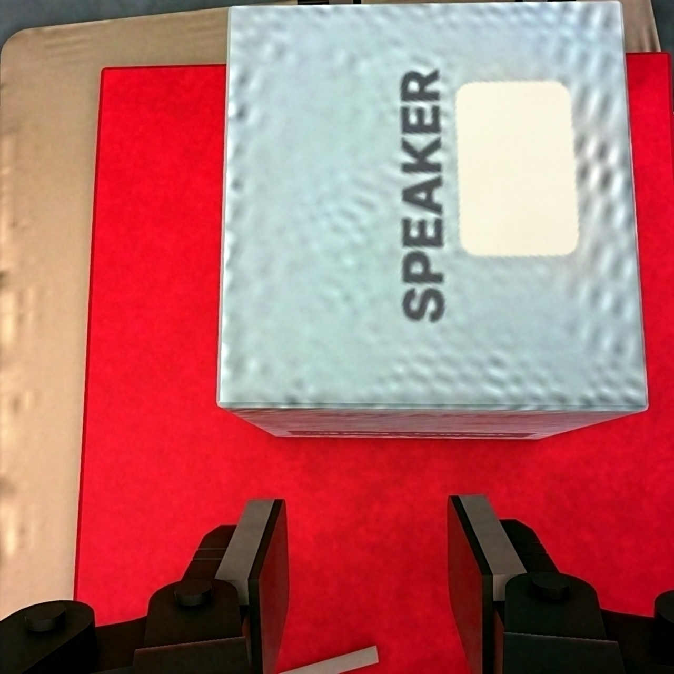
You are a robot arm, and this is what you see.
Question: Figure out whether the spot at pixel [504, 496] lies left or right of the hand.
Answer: right

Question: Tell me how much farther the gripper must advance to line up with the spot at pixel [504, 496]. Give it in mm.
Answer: 57 millimeters

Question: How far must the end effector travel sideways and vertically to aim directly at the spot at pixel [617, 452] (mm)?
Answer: right by 65 millimeters / up by 3 millimeters

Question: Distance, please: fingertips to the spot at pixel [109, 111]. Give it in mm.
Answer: 153 millimeters

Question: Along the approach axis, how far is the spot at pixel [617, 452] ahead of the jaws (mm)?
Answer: 60 millimeters

